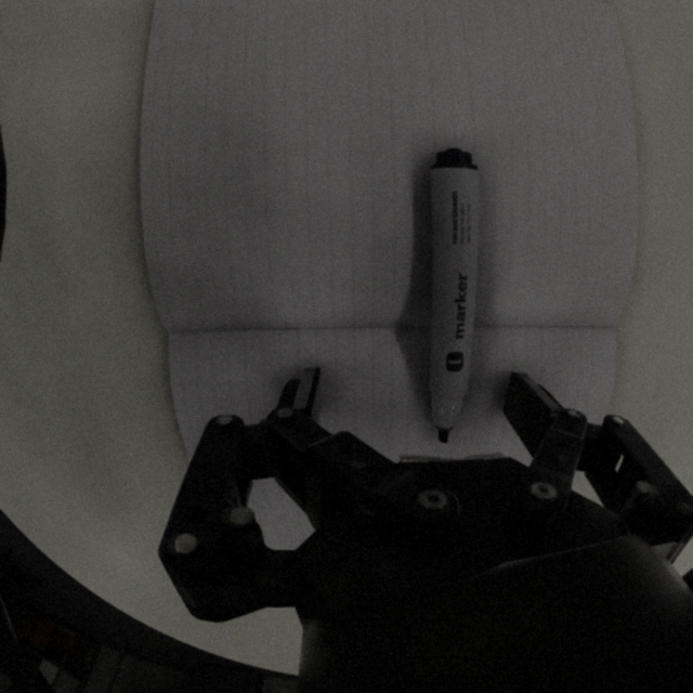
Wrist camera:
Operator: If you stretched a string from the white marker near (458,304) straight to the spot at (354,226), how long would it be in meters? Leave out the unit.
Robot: 0.048
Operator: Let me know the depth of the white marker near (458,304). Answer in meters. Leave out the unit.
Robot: 0.126
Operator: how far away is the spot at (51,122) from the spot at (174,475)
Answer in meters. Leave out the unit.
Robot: 0.216
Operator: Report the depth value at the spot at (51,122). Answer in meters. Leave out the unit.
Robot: 0.118
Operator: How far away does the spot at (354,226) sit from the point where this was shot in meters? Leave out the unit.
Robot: 0.130
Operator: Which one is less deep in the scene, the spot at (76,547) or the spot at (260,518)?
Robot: spot at (260,518)
